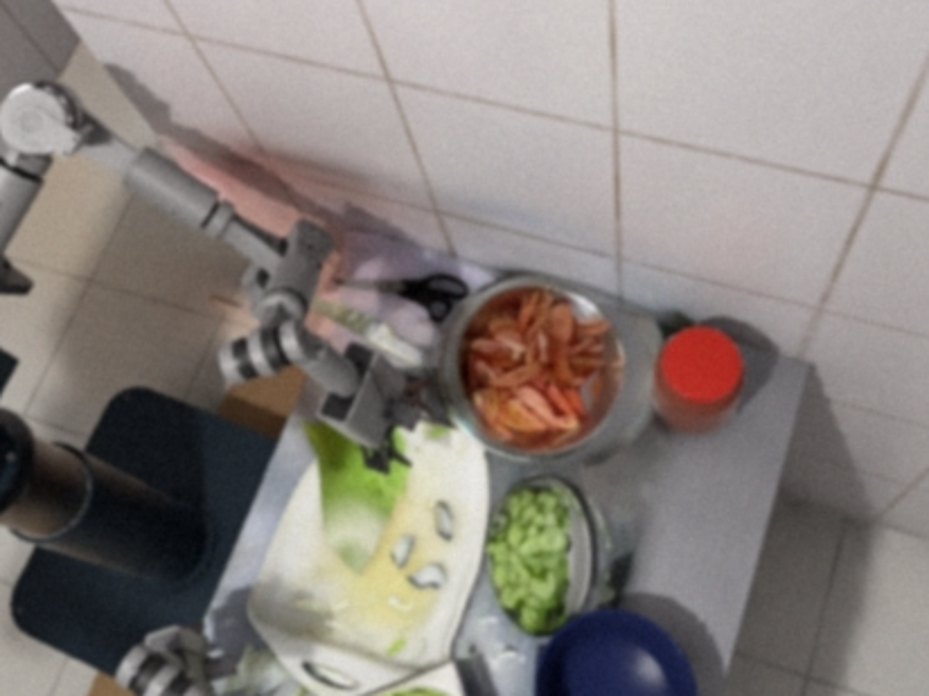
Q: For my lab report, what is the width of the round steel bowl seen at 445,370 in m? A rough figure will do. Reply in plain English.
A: Looks like 0.3 meters.
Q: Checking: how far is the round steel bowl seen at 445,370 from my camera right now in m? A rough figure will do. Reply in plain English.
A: It's 1.6 meters away.
